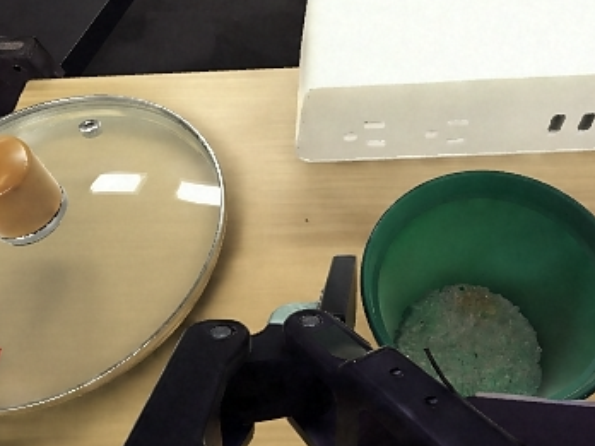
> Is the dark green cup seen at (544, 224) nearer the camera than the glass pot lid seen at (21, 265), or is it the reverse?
Of the dark green cup seen at (544, 224) and the glass pot lid seen at (21, 265), the shallower in depth is the dark green cup.
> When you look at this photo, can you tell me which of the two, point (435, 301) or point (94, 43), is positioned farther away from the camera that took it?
Of point (435, 301) and point (94, 43), the camera is farther from point (94, 43).
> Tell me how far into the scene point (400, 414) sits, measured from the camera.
From the lens, point (400, 414) is about 0.082m away.
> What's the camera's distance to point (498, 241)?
Along the camera's viewing axis, point (498, 241) is 0.181m out.
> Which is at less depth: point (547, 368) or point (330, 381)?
Checking point (547, 368) against point (330, 381), the one with less depth is point (330, 381).
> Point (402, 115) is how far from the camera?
In camera coordinates, point (402, 115) has a depth of 0.238m.
